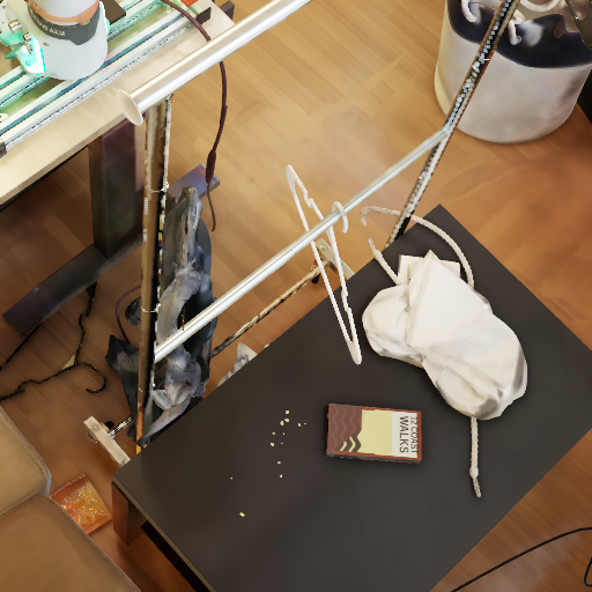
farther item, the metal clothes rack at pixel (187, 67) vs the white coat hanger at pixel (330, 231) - The white coat hanger
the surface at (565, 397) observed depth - 7.7 ft
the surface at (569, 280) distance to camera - 9.7 ft
